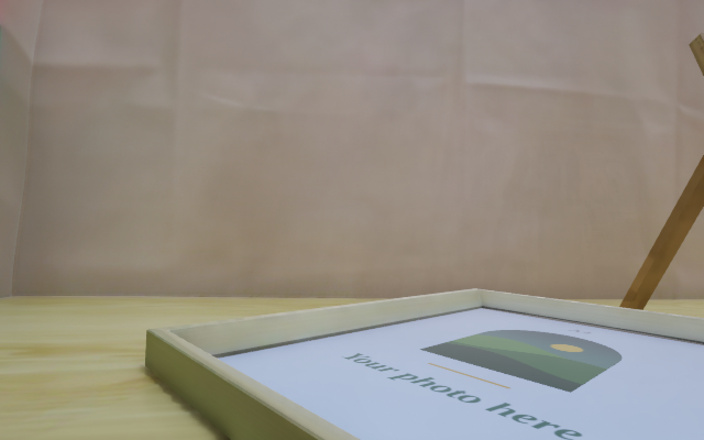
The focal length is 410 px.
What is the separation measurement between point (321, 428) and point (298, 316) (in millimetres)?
156

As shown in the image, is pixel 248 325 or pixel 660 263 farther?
pixel 660 263

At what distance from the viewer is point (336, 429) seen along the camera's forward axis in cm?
10.7

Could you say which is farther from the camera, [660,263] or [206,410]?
[660,263]

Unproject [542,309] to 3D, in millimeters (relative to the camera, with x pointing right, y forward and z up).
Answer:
(166, 354, -78)

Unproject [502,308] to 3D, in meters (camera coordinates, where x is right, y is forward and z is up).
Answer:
(0.139, 0.377, -0.082)

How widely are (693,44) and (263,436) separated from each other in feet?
1.328

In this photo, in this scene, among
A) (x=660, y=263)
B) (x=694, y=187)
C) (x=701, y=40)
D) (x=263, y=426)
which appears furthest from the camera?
(x=660, y=263)

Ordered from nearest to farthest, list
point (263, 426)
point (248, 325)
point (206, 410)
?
1. point (263, 426)
2. point (206, 410)
3. point (248, 325)

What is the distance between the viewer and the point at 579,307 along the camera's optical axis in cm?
33.7

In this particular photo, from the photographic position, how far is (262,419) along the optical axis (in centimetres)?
12.3

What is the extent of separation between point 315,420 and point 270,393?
0.024 m

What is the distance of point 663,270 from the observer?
36.6 centimetres

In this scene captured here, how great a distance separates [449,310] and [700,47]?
28.1 cm

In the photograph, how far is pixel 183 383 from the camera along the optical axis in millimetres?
170

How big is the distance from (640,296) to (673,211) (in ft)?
0.269

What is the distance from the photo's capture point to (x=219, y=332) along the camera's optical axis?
223mm

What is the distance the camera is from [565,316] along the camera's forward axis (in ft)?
1.108

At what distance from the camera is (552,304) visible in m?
0.352

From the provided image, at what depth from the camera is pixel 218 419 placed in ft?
0.473

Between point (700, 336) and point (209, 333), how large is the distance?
1.040 feet

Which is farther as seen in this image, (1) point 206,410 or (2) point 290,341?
(2) point 290,341

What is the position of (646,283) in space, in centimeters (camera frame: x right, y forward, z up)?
(26.7, 36.9, -5.7)
